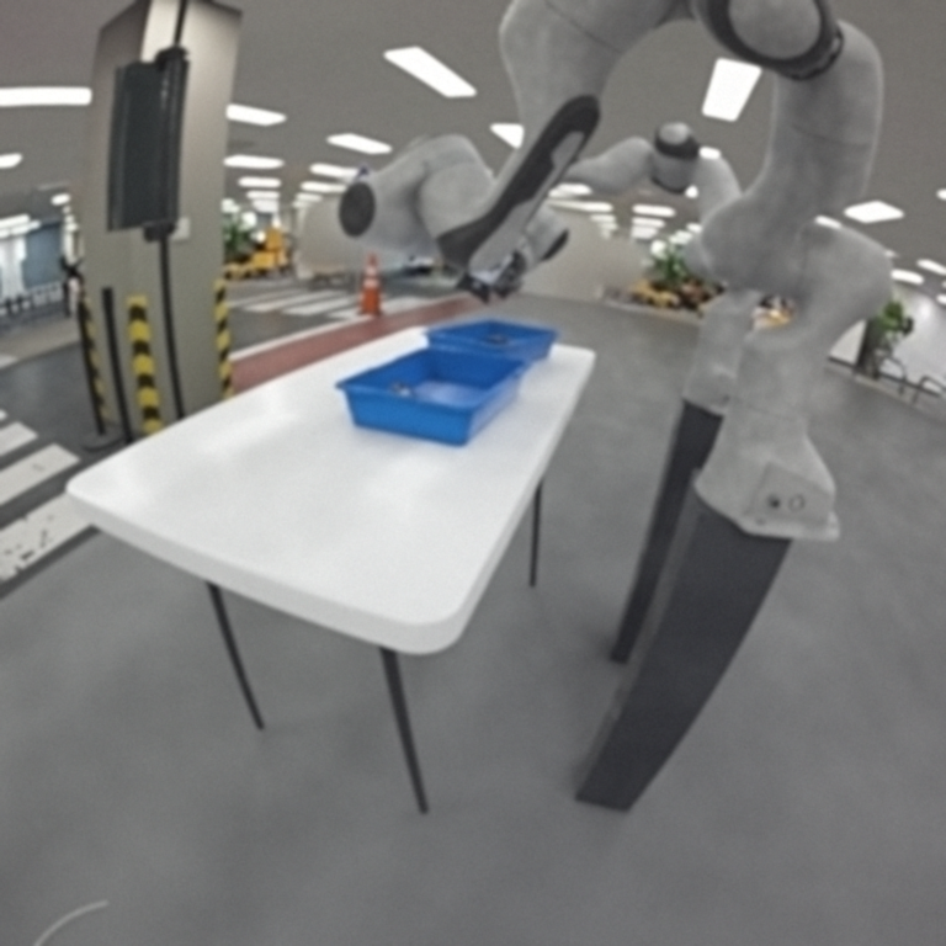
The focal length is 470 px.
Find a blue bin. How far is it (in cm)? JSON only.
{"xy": [429, 371], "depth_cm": 95.8}
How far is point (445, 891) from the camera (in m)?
0.717
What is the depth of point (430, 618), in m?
0.377
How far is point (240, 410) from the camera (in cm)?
78.3
